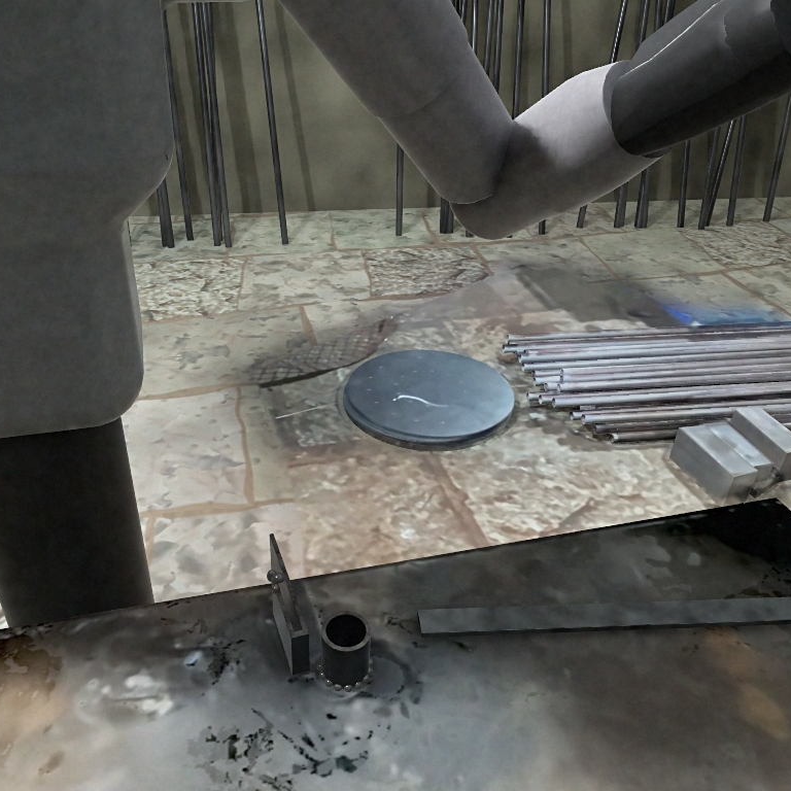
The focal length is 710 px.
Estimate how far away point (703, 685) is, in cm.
45.1
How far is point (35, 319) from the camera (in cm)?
44.1
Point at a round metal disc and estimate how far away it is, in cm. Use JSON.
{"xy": [390, 407], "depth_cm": 209.9}
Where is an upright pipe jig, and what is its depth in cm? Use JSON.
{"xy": [351, 638], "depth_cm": 46.3}
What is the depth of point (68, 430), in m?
0.513
